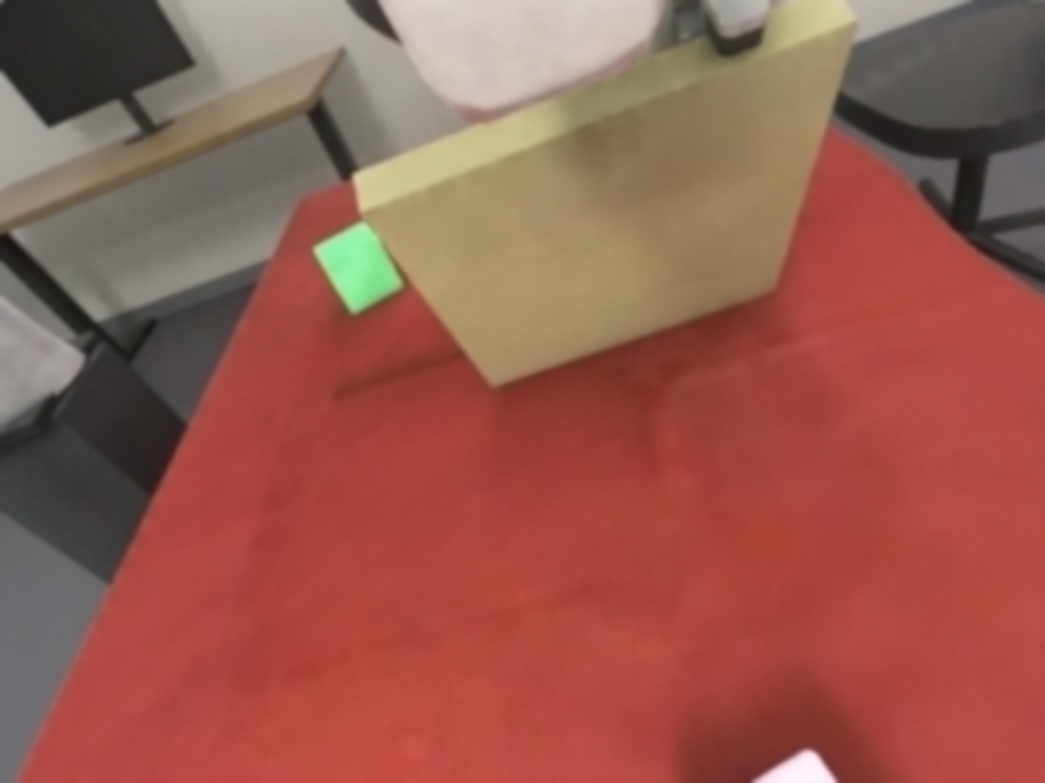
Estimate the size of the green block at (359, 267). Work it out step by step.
Real size ≈ 7.5 cm
Edges: (341, 235), (377, 299)
Size in the image = sqrt((377 - 341)^2 + (299 - 235)^2) = 73 px
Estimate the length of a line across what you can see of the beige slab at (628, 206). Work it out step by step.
Real size ≈ 20.2 cm
Edges: (418, 289), (824, 129)
Size in the image = sqrt((824 - 418)^2 + (289 - 129)^2) = 436 px
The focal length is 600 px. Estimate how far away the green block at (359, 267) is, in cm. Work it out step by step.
Depth = focal length * real size / size in the image = 600 * 7.5 / 73 = 61.6 cm
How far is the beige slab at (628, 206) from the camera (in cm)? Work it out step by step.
Depth = focal length * real size / size in the image = 600 * 20.2 / 436 = 27.8 cm
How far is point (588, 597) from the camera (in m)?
0.293
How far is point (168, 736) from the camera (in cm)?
31.2
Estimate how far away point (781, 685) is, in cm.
23.9
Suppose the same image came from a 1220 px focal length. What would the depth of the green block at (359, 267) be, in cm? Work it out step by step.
Depth = focal length * real size / size in the image = 1220 * 7.5 / 73 = 125.3 cm
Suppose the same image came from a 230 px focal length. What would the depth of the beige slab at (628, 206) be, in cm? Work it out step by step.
Depth = focal length * real size / size in the image = 230 * 20.2 / 436 = 10.7 cm
